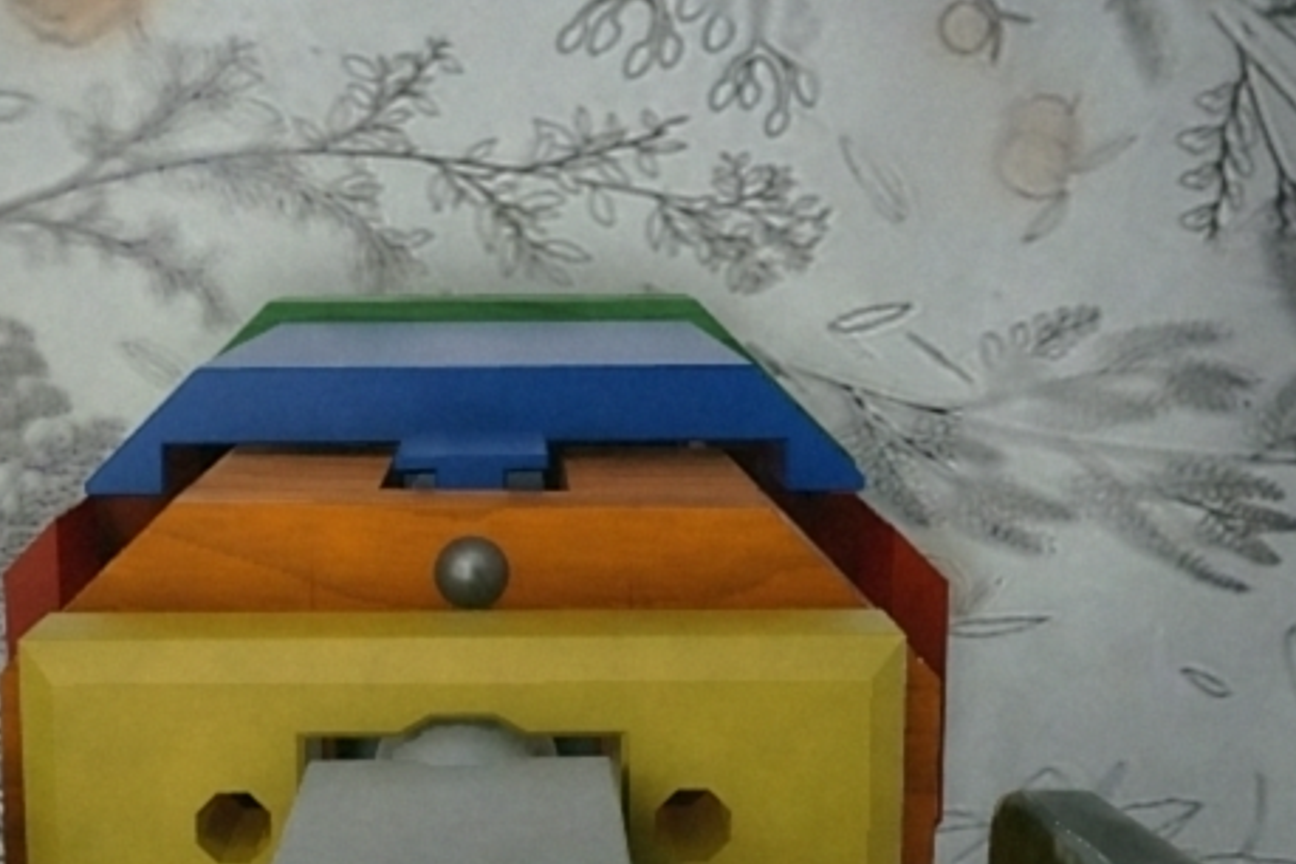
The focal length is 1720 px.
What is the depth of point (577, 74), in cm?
22.9
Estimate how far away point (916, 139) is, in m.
0.230
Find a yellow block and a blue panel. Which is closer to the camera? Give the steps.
Yellow block: at (758, 684), depth ~ 12.6 cm
Blue panel: at (597, 379), depth ~ 15.9 cm
Compare the depths: 12.6 < 15.9
Answer: yellow block
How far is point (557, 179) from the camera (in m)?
0.231
